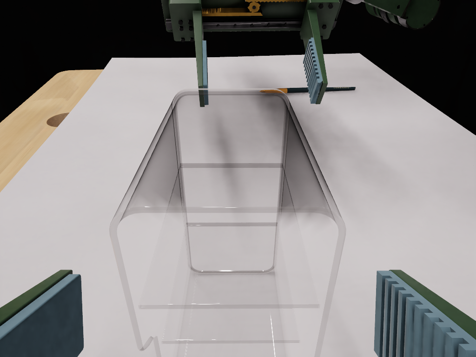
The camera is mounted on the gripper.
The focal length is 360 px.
<question>my fingertips and pixel [358, 234], less than 50 centimetres apart? Reply YES or NO.</question>
<answer>YES</answer>
<question>Work out how far left or right pixel [8, 234] is from the claw. Answer in cm. Roughly is fine. Number only. Use signs: + is right.</question>
<answer>-17</answer>
<question>Am I, at my fingertips, closer than 10 centimetres to pixel [81, 163]? Reply YES or NO.</question>
<answer>NO</answer>
<question>how far forward along the approach axis is pixel [8, 234] relative to the finger tips
Answer in cm. Roughly is fine. Number only.</question>
<answer>17</answer>
